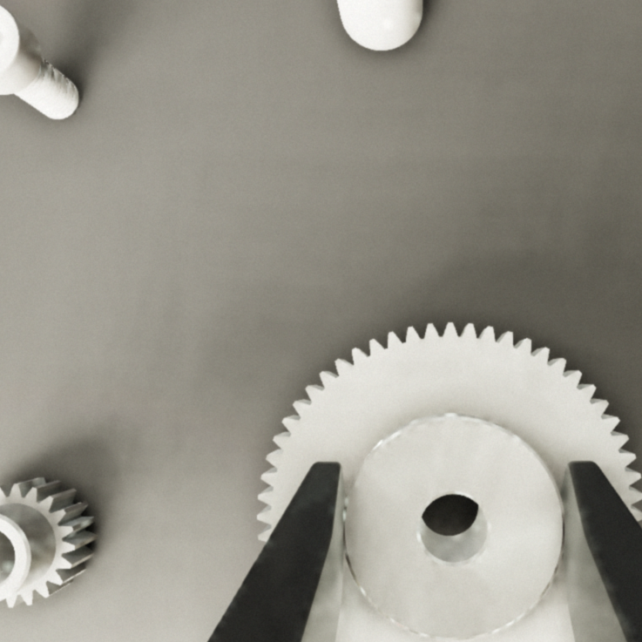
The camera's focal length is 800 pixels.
the screw at 10,45 lateral displacement from the jaws (cm; positive means left) ... 7
end effector to the screw at 10,45 axial (cm) ... 5
